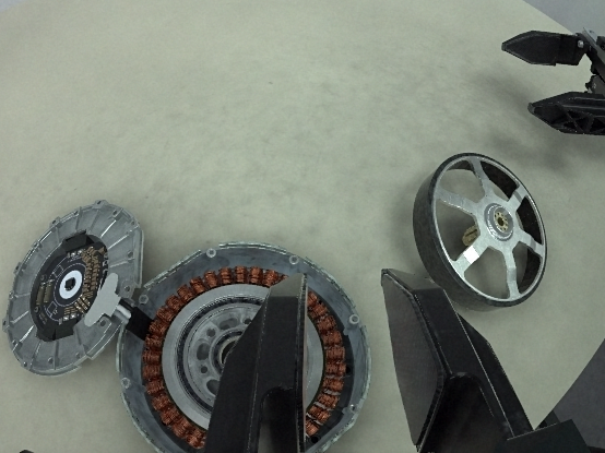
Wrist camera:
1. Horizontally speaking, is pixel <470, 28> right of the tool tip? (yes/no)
yes
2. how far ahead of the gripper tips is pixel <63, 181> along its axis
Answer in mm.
94mm
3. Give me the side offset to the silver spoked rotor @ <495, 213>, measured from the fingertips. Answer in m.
0.084m right
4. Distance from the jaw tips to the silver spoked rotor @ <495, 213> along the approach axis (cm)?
5.9cm
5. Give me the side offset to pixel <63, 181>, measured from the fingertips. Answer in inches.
6.7in left
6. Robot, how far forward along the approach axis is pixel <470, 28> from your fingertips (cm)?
33.3cm
